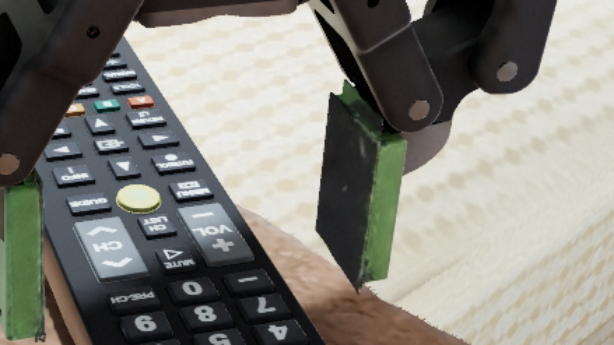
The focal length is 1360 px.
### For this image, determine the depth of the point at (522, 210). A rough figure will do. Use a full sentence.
The z-distance from the camera to the point at (522, 210) is 24 in.

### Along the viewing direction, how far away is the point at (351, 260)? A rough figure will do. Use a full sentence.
The distance from the camera to the point at (351, 260) comes out to 12 in.

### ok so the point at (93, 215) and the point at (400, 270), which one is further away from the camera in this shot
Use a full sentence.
In terms of distance to the camera, between the point at (93, 215) and the point at (400, 270) the larger belongs to the point at (400, 270).

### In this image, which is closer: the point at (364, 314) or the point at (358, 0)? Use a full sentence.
Between the point at (364, 314) and the point at (358, 0), the one that comes first in depth is the point at (358, 0).

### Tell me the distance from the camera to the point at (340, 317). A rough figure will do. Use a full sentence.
The estimated depth of the point at (340, 317) from the camera is 13 in.

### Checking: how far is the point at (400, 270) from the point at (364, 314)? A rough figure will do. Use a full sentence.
The 3D distance between the point at (400, 270) and the point at (364, 314) comes to 9 in.

